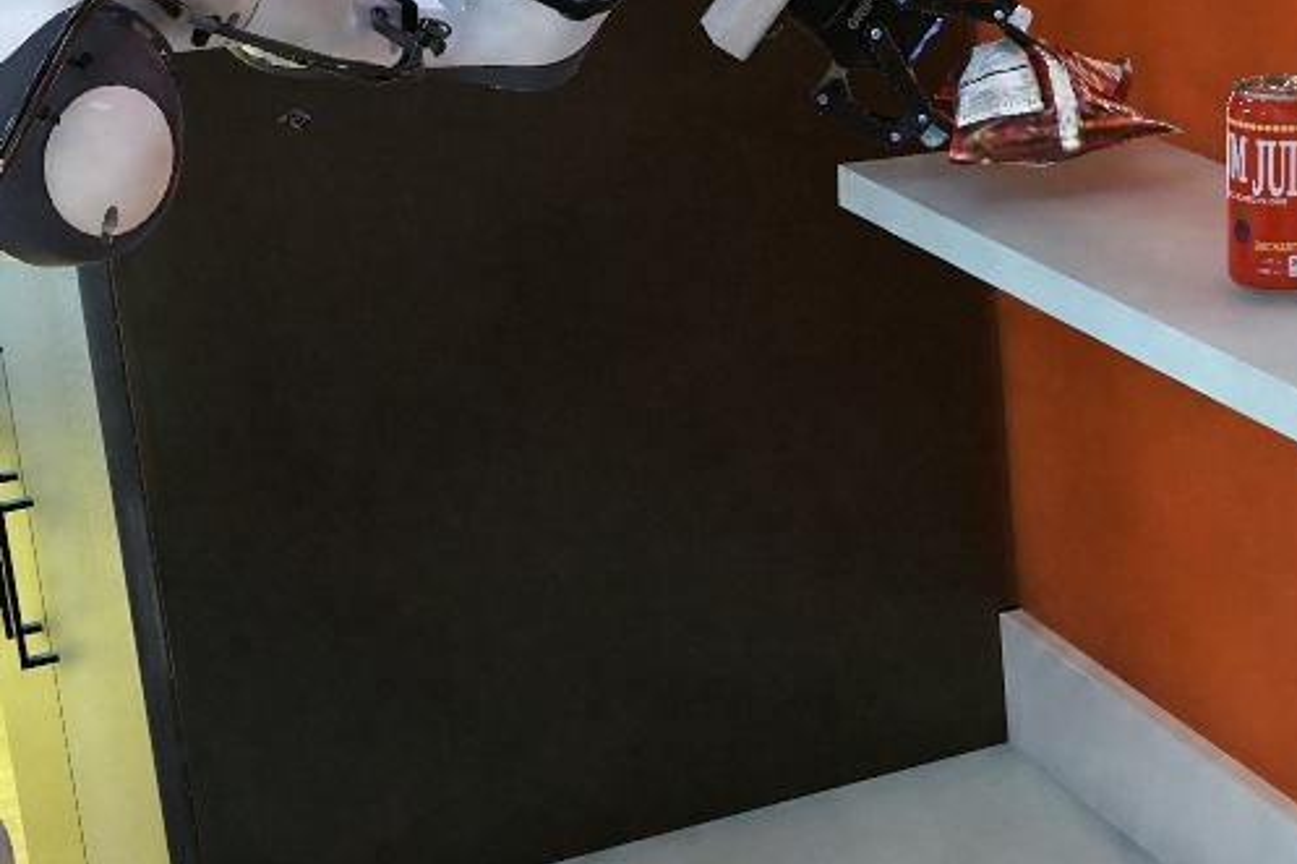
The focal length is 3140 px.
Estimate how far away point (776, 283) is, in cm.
215.0
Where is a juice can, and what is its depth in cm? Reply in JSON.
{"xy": [1287, 217], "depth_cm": 157.3}
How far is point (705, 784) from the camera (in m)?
2.216
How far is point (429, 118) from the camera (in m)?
2.024
